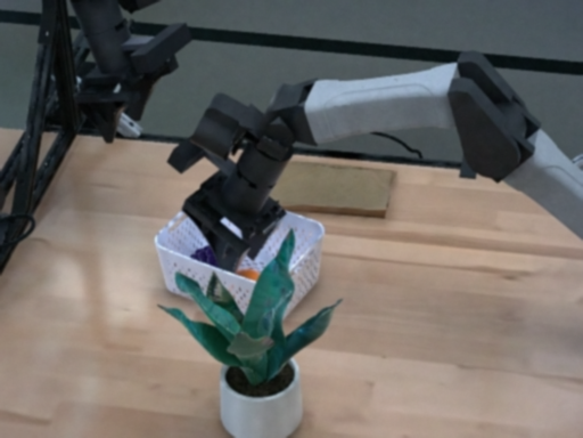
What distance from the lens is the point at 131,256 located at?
199.6 centimetres

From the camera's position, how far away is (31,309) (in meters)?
1.91

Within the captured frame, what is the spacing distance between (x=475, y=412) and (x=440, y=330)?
15.2cm

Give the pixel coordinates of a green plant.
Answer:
(273,371)

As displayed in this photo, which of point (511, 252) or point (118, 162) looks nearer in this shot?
point (511, 252)

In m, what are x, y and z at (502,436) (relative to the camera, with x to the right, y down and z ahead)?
(0.252, 0.258, 1.713)

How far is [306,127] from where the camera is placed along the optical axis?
5.607 feet

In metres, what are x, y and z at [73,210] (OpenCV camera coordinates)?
(-0.316, -0.012, 2.082)

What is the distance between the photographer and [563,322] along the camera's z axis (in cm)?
187.0

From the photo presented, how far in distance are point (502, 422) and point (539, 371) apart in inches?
4.08

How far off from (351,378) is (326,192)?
37.7cm

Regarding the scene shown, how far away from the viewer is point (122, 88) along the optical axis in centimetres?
196.3

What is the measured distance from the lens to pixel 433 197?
6.851ft

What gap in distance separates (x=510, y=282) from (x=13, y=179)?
748 mm

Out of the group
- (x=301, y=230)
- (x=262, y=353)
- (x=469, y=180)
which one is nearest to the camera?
(x=262, y=353)

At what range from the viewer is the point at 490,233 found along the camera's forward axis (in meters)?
2.02

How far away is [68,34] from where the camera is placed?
2135mm

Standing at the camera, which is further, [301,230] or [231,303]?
[301,230]
